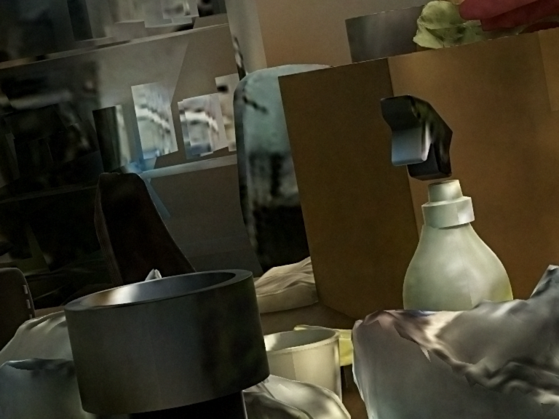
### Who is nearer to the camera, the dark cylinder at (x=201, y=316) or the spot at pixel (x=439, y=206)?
the dark cylinder at (x=201, y=316)

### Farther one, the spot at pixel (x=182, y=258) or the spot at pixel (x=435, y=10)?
the spot at pixel (x=182, y=258)

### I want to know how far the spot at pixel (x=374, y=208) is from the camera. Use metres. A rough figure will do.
1.5 metres

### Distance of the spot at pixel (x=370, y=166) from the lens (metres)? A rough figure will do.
1.5 metres

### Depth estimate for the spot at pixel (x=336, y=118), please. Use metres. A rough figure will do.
1.6 metres

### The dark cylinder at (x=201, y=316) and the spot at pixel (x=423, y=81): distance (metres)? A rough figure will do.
0.7 metres

